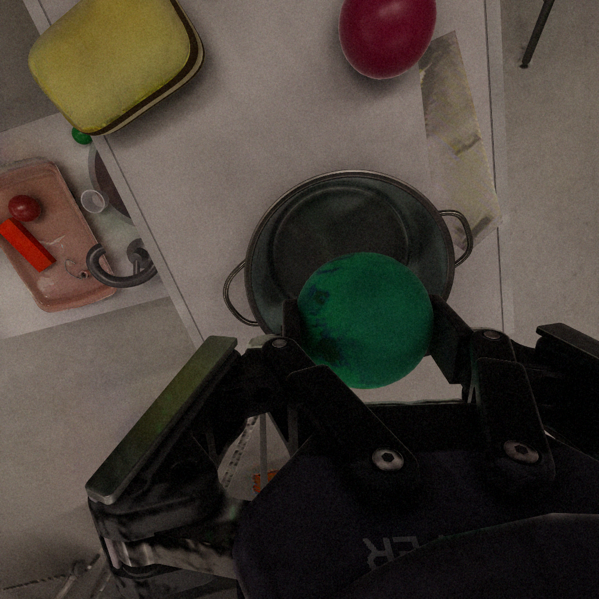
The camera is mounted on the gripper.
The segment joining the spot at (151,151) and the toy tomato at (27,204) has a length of 17.1 inches.
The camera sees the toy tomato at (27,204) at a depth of 21.8 inches.
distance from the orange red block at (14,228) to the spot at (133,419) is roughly 38.7 inches
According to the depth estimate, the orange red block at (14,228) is 23.0 inches from the camera.
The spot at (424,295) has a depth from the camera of 5.8 inches.
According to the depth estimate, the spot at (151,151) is 9.6 inches from the camera.
